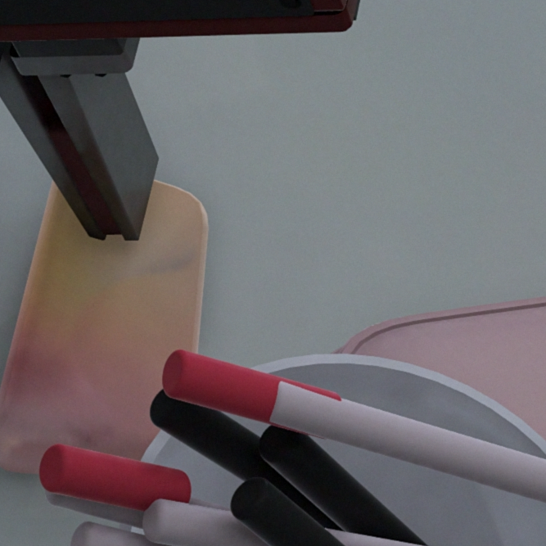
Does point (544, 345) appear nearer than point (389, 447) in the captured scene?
No

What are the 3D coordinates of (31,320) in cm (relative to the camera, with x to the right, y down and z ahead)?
(-5.5, 1.1, 57.9)

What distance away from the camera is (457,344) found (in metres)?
0.56

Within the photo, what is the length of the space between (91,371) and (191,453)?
12.4 centimetres

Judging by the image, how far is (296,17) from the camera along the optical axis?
1.631ft

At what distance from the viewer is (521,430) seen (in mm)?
452

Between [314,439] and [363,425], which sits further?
[314,439]

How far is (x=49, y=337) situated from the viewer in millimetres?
577

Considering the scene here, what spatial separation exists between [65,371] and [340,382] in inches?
5.06

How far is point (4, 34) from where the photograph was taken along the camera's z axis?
0.52 metres

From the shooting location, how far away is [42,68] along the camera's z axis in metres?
0.53

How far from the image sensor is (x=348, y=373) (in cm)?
45.8

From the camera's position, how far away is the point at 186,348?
23.03 inches

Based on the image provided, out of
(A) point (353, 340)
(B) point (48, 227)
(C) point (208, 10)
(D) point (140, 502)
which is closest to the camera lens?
(D) point (140, 502)

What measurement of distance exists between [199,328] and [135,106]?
0.05m

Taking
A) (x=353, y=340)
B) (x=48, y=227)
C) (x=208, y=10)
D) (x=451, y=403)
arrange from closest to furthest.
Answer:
(x=451, y=403)
(x=208, y=10)
(x=353, y=340)
(x=48, y=227)

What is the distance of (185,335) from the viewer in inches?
23.10

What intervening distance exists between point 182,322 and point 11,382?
0.04 metres

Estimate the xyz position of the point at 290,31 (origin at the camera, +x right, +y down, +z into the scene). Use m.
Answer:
(0.003, -0.048, 0.501)

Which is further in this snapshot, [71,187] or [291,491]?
[71,187]

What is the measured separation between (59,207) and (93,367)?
0.145ft

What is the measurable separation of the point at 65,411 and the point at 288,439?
15.6 cm

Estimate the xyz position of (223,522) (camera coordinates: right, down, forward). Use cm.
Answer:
(-0.8, 4.1, 41.6)
